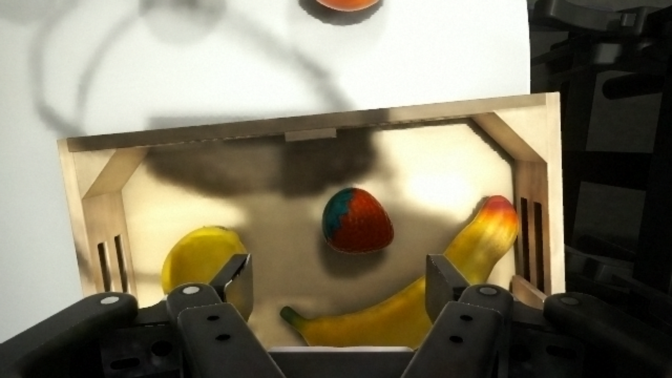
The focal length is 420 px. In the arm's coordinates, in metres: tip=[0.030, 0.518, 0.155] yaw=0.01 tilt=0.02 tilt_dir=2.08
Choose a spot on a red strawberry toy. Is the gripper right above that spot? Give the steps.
Red strawberry toy: pixel (359, 234)
Where the gripper would land: (339, 220)
Error right in the picture: about 0.013 m
Error up in the picture: about -0.008 m
Picture right, in the arm's axes = (cos(yaw), sin(yaw)) = (cos(0.01), sin(0.01)) = (1.000, 0.010)
Picture up, in the arm's axes = (-sin(yaw), cos(yaw)) = (-0.010, 1.000)
Move = error right * picture right + error up * picture up = 0.013 * (1.000, 0.010) + (-0.008) * (-0.010, 1.000) = (0.013, -0.008) m
Target = tip + move = (0.030, 0.518) + (0.013, -0.008) = (0.043, 0.510) m
Distance to move = sqrt(0.013^2 + (-0.008)^2) = 0.015 m
Lined up (within 0.02 m)? 0.015 < 0.02, so yes
